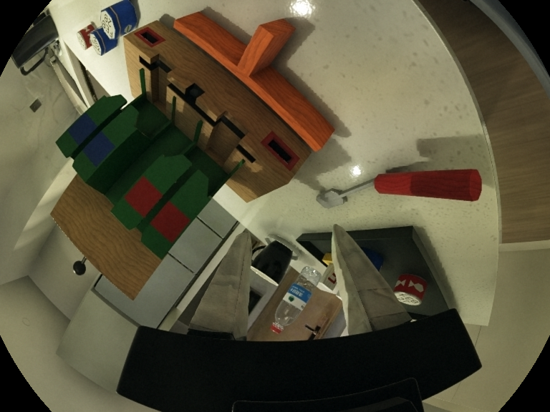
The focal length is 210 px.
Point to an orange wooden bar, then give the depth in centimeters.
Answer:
[213, 36], 13.3 centimeters

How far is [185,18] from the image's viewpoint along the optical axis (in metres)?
0.122

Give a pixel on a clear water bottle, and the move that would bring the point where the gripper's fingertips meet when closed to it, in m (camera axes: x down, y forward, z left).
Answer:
[294,294], offset (0.219, 0.408, -0.043)

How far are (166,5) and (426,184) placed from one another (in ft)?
0.988

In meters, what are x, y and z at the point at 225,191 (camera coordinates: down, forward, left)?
(-0.035, 0.484, 0.117)

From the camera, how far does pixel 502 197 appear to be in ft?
2.207

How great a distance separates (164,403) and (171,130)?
273 millimetres

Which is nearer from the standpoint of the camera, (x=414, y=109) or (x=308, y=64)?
(x=414, y=109)

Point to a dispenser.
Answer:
(177, 164)

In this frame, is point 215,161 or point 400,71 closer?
point 400,71

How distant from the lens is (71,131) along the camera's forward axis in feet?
0.421

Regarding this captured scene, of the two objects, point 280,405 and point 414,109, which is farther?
point 414,109

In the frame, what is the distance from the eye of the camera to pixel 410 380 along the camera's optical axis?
26 mm

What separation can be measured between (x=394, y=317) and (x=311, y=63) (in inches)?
6.62

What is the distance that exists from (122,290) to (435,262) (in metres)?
0.416

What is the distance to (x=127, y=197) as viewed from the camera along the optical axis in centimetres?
15.3

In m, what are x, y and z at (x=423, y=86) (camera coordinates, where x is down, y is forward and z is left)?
(-0.079, 0.097, -0.098)

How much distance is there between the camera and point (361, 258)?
8.8cm

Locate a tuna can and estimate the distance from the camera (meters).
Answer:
[409, 288], 0.257 meters

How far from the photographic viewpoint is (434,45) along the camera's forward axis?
0.071m

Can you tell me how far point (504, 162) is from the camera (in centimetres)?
56.1
